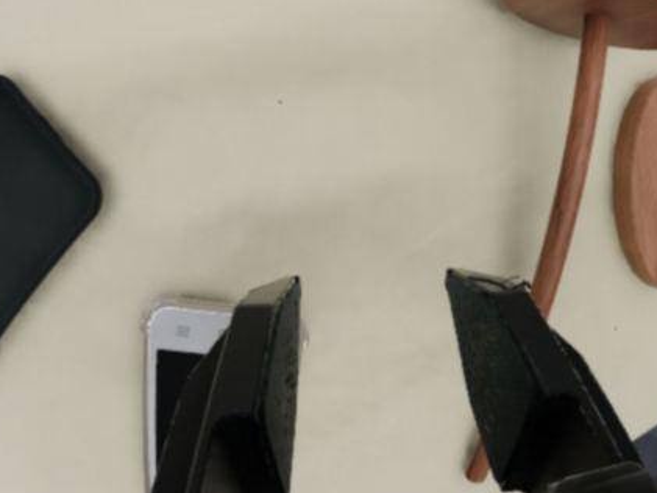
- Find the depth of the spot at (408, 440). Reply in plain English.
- The range from the camera to the spot at (408, 440) is 0.202 m.
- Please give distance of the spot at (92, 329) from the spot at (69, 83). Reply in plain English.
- The distance from the spot at (92, 329) to the spot at (69, 83) is 0.096 m.
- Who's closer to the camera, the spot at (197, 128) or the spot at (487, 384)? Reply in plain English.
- Of the spot at (197, 128) and the spot at (487, 384), the camera is closer to the spot at (487, 384).
